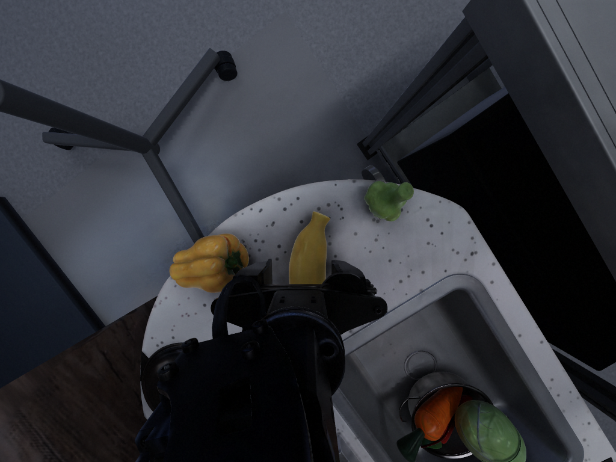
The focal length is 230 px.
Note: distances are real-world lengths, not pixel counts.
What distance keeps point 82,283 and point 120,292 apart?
0.139 meters

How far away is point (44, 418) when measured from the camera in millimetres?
185

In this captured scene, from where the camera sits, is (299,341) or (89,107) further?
(89,107)

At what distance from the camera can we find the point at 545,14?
158mm

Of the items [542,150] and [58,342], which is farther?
[58,342]

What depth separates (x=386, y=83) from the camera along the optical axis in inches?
28.20

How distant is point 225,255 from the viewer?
0.185 m

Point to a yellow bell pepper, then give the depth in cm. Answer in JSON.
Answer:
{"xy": [212, 263], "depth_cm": 17.0}

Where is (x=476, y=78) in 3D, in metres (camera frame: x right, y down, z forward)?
(0.387, -0.351, 0.523)

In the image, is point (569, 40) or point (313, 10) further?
point (313, 10)

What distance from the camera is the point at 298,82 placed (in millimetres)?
721

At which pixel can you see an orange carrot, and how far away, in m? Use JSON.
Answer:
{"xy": [433, 422], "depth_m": 0.249}

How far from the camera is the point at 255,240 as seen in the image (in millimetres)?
220

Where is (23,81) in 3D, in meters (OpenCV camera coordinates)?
(-0.922, -0.485, 0.737)

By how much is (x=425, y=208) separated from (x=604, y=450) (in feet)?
1.059

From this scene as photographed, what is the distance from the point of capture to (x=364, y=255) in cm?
21.9

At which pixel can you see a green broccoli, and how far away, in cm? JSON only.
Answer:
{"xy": [380, 200], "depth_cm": 18.8}

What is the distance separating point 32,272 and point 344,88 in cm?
120.5

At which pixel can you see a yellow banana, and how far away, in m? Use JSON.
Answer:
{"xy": [302, 272], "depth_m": 0.188}

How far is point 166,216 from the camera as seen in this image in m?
0.779

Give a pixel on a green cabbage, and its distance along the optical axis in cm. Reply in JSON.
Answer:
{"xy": [474, 428], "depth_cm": 23.8}

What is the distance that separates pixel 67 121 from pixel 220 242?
0.492 metres
